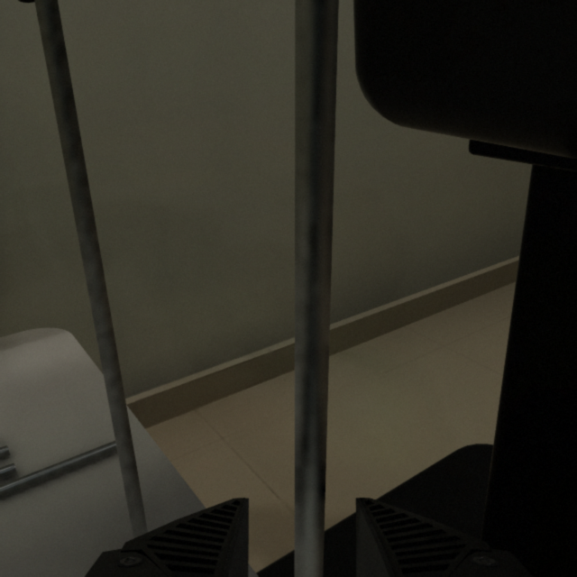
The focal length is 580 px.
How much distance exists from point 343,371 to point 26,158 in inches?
41.35

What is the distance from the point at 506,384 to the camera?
1.687ft

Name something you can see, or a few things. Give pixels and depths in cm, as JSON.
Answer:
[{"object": "silver metal rod", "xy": [314, 35], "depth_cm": 11.8}]

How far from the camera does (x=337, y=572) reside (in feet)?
2.39

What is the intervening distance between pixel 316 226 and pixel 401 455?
1368mm

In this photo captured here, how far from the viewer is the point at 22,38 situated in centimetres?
111.3

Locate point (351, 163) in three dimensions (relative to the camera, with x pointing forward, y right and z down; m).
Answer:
(1.684, 0.182, -0.363)

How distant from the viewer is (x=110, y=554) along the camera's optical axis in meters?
0.13

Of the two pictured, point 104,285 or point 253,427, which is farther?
point 253,427

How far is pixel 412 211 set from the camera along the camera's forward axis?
74.80 inches

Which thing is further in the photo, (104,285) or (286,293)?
(286,293)

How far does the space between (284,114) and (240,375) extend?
28.79 inches

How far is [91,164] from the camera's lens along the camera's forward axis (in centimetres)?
126.0

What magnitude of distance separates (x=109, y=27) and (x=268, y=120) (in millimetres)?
440

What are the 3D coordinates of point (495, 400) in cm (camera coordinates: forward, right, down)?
(160.5, 57.3, 31.1)

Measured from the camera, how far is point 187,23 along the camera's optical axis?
128.5cm

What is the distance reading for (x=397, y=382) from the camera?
170.2cm

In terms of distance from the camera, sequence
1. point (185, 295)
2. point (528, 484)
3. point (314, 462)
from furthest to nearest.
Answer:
1. point (185, 295)
2. point (528, 484)
3. point (314, 462)
